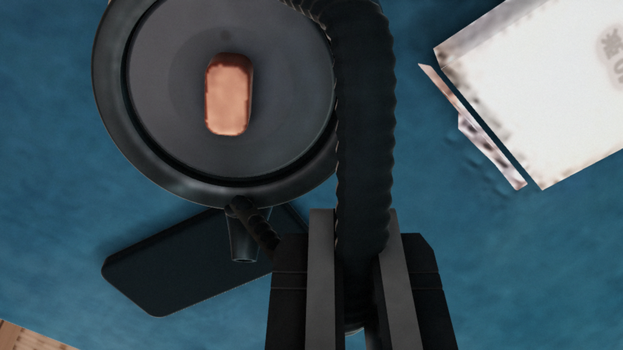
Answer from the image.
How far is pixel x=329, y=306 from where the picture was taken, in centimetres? 10.1 centimetres
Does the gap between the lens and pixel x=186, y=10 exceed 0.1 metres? yes
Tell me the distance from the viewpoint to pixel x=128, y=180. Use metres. 0.286 metres
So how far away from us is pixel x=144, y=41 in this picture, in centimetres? 15.4 centimetres
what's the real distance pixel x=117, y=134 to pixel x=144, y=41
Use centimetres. 3.0 centimetres
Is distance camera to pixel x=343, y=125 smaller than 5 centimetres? no
